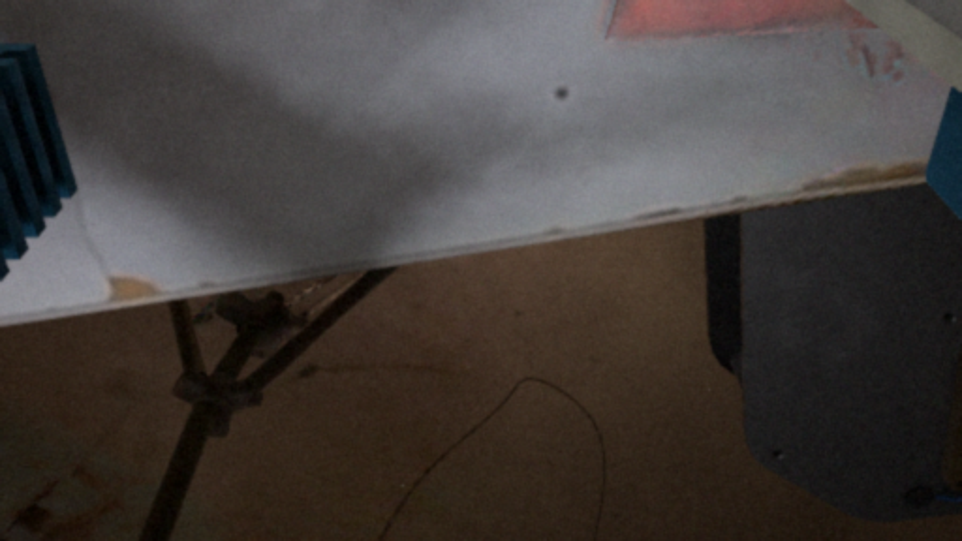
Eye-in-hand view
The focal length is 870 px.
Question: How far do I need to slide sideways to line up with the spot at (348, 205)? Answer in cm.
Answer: Left by 3.8 cm.

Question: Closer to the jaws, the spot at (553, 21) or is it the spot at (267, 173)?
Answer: The spot at (553, 21).

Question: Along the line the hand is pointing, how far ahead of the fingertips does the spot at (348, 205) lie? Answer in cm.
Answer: ~12.4 cm.

